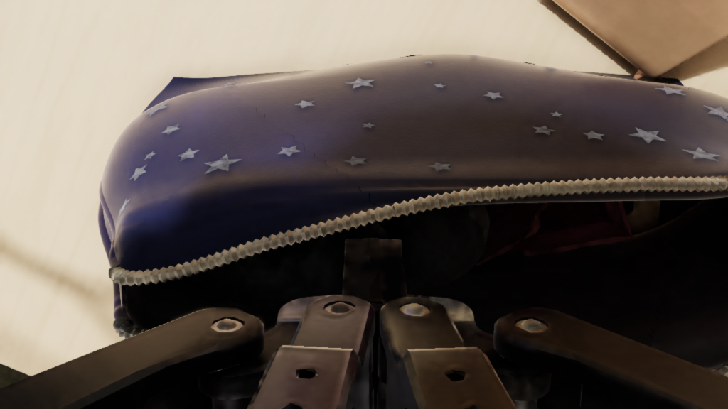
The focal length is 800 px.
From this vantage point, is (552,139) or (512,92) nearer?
(552,139)

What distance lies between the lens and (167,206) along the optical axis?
0.164 m

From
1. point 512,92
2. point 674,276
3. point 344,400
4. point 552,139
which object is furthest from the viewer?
point 674,276

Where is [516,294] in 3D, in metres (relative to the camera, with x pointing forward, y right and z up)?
(0.243, 0.046, -0.027)

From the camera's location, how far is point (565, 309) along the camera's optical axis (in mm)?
232

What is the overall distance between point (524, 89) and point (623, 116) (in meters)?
0.027

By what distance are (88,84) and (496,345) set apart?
19.3cm

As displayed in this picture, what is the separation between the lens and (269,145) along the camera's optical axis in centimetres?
18.2

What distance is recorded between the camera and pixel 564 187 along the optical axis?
0.151m

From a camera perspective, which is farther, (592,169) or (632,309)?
(632,309)

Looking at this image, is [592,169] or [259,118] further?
[259,118]

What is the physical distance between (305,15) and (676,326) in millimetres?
148

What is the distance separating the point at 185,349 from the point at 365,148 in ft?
0.242

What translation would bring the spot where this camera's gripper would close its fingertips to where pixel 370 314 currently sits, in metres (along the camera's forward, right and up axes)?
(-0.049, -0.001, 0.000)

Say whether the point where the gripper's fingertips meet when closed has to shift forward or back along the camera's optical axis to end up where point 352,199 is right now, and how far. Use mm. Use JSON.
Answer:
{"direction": "back", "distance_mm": 21}

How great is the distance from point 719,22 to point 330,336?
16.2 cm

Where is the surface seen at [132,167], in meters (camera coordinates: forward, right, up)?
(0.190, -0.055, 0.009)

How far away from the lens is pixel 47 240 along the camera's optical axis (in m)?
0.286

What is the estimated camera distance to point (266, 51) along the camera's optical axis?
0.870 feet

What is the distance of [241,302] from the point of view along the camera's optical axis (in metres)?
0.198

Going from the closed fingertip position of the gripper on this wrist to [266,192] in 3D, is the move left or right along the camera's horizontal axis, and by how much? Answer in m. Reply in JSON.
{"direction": "left", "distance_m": 0.022}

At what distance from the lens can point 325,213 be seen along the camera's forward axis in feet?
0.511

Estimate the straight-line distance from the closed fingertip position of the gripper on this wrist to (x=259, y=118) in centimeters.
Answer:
5.0

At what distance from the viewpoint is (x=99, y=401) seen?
107 millimetres

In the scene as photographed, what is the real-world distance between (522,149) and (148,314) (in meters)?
0.093

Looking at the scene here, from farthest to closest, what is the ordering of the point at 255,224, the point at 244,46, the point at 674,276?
the point at 244,46, the point at 674,276, the point at 255,224

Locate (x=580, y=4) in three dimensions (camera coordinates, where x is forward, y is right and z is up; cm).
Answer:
(24.2, 6.5, 6.1)
